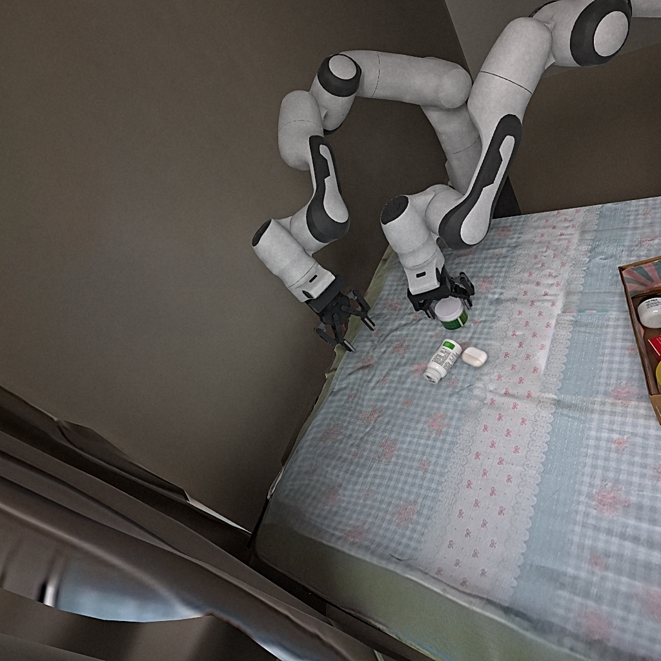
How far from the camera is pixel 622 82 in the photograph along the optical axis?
7.752 feet

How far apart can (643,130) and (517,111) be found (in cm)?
159.0

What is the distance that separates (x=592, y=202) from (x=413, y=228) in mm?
1349

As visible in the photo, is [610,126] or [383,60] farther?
[610,126]

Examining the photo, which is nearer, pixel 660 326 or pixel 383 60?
pixel 660 326

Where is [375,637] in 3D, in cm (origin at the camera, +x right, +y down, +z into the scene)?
(12.4, 84.9, 135.8)

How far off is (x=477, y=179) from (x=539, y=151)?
5.631ft

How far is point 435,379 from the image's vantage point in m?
1.104

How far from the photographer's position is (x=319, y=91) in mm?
1181

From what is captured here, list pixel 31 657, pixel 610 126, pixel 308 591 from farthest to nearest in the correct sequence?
pixel 610 126 → pixel 308 591 → pixel 31 657

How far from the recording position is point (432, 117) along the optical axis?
1.415 metres

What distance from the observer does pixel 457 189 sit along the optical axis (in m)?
1.551

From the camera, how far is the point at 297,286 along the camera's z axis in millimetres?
1058

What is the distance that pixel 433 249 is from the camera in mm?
1050

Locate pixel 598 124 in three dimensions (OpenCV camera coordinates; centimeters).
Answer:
(123.5, -95.0, 226.0)

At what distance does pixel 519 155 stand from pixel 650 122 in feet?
1.795

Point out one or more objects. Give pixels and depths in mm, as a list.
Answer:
- white pill bottle (441, 362): 1111 mm

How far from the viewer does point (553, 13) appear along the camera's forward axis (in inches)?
35.52
